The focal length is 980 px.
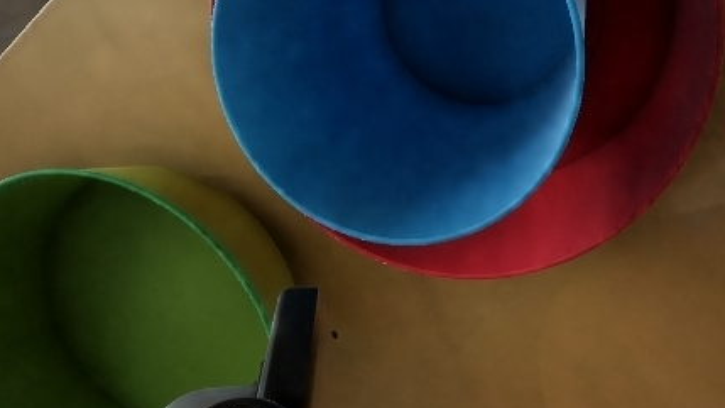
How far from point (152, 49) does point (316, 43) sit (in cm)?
8.5

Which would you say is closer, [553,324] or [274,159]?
[274,159]

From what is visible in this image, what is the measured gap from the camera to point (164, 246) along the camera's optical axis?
0.326 meters

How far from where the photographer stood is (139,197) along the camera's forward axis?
323 mm

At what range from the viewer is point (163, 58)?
30.5 cm

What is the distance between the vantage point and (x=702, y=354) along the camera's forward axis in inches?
11.01

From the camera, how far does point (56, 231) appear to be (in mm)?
338

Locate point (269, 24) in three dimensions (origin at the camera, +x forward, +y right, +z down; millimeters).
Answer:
(219, -21, -40)

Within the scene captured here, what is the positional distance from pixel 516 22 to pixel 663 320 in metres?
0.095

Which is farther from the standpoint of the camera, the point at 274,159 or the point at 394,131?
the point at 394,131

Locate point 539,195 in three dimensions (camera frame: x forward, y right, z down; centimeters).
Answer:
(26.7, 4.9, -0.2)

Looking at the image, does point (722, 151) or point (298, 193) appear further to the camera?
point (722, 151)

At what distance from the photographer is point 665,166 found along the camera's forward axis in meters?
0.226

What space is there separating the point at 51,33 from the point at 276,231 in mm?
96

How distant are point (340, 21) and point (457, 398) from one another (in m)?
0.129

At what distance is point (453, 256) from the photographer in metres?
0.253

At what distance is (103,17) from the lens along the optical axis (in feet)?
1.006

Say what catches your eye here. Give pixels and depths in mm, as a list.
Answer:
- blue cup (392, 109): 256 mm
